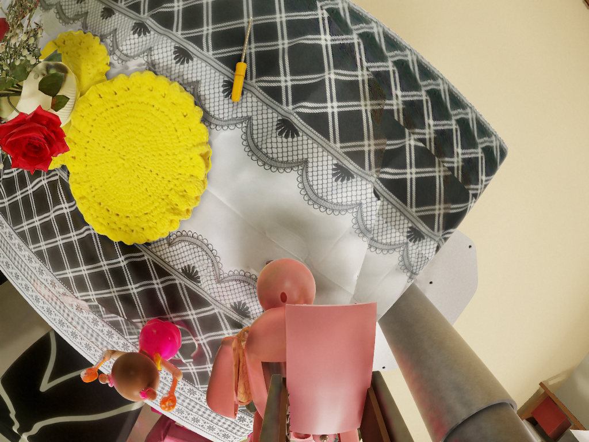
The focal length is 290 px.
[request] What is the true 3D distance from the yellow handled screwdriver @ (238,78) to the pink dress doll toy @ (146,366)?
[reply] 17.1 inches
[request] Quick one: depth of the pink dress doll toy @ (146,366)?
[reply] 13.9 inches
[request] For this image, determine the depth of the rose bouquet @ (39,145).
[reply] 10.0 inches
[request] How much larger is the depth of the yellow handled screwdriver @ (238,78) than that of the pink curved panel @ (337,354)?
[reply] 11.5 inches
[request] Identify the one closer to the camera: the yellow crochet mat @ (127,128) or the spot at (239,388).
[reply] The spot at (239,388)
[request] Can you tell if the spot at (65,375) is closer to the camera than the spot at (493,346)?
[reply] Yes
[request] Tell me by how much the spot at (130,110) is farther from the camera than the spot at (264,431).
[reply] 12.4 inches
[request] Say the depth of the spot at (339,141).
[reply] 16.2 inches
